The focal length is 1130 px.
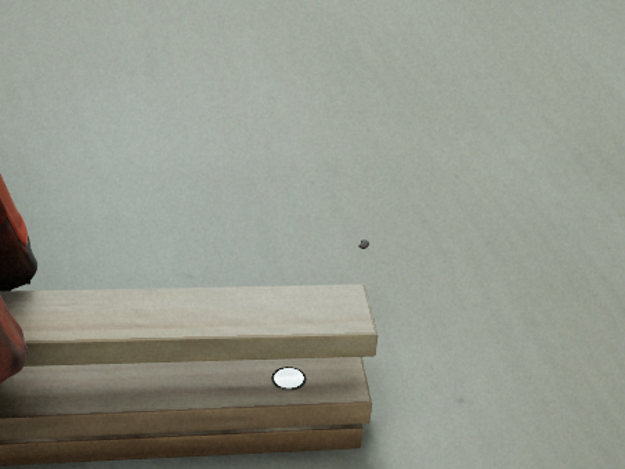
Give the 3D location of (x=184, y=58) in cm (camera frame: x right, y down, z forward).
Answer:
(-4.4, -6.1, 39.2)

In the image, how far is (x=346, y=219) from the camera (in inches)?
12.43

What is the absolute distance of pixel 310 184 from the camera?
12.97 inches

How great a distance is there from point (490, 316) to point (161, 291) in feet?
0.300

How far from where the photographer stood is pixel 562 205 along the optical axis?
0.328 m

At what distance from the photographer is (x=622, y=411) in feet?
0.844

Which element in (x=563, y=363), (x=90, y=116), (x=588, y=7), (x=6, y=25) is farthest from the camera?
(x=588, y=7)

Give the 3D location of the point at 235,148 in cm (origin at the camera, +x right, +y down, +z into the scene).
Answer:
(-2.3, -2.6, 34.4)

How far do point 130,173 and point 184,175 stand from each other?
0.016 metres

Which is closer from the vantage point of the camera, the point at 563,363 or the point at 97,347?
the point at 97,347

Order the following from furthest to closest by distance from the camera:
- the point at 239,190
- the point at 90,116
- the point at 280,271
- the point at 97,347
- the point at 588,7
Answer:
the point at 588,7 > the point at 90,116 > the point at 239,190 > the point at 280,271 > the point at 97,347

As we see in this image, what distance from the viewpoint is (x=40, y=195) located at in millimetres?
317

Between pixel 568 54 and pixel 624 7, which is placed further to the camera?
pixel 624 7

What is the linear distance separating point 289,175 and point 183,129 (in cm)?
4.1

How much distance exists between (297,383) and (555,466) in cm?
5.8

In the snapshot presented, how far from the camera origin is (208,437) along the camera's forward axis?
0.235 m

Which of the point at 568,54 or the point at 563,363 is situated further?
the point at 568,54

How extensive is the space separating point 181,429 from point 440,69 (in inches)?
7.98

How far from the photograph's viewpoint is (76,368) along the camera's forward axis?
24.0cm

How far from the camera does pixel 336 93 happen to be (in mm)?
377

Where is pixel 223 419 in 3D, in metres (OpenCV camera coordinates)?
(-0.019, 0.038, 0.234)

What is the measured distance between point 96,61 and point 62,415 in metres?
0.186

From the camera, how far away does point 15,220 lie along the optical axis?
0.745 ft
